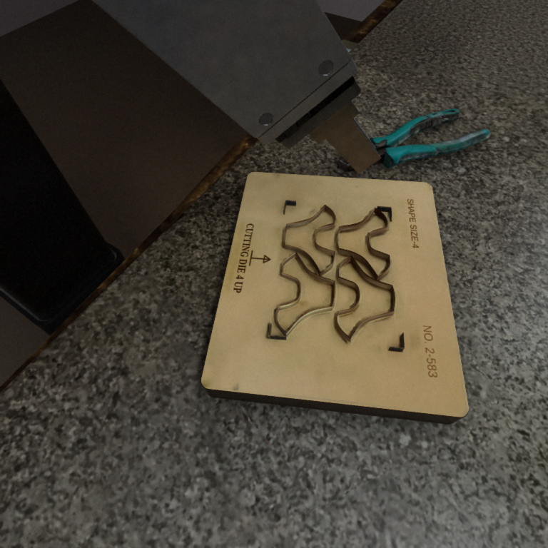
Operator: Which is nearer to the camera, would you say: the light wooden template board at (364, 307) or the teal handled diagonal cutters at (389, 150)?
Robot: the light wooden template board
Operator: Which is nearer to the camera, would you say: pixel (100, 152) or pixel (489, 400)?
Robot: pixel (489, 400)
Operator: Which is nearer to the camera, would you say: pixel (130, 260) or pixel (442, 398)?
Robot: pixel (442, 398)
Operator: Quick check: how far is pixel (307, 402) from the light wooden template board at (364, 307) in mm?
Robot: about 80 millimeters
Operator: distance camera pixel (184, 501)
Use mm.
Robot: about 223 millimeters
